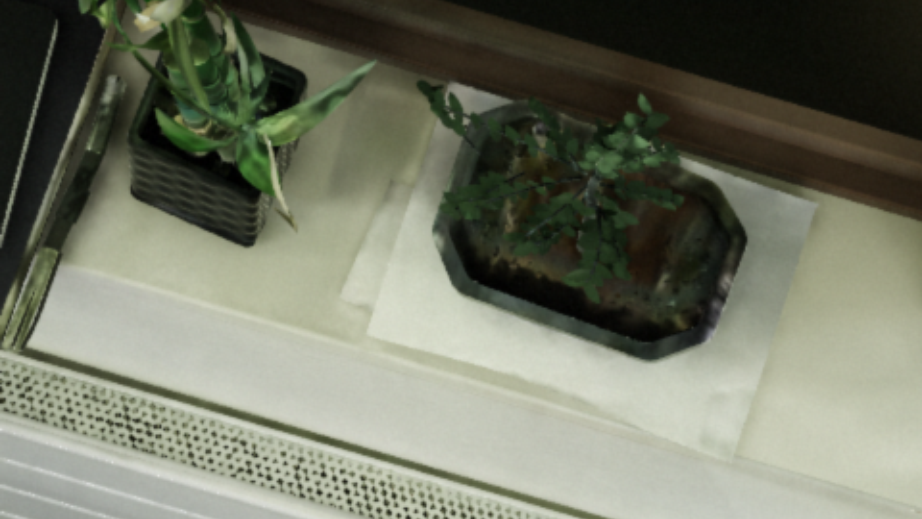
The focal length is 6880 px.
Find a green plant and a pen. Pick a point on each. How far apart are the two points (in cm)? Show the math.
Green plant: pixel (621, 256), depth ≈ 309.8 cm
Pen: pixel (110, 108), depth ≈ 321.4 cm
Difference in the image plane ≈ 25.5 cm
Depth difference = 321.4 − 309.8 = 11.6 cm
Distance = √(difference in the image plane² + depth difference²) = √(25.5² + 11.6²) = 28.0 cm
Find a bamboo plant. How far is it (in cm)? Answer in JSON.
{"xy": [229, 131], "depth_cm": 313.3}
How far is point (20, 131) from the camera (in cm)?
320.0
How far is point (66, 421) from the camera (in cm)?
337.9
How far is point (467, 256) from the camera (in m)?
3.169
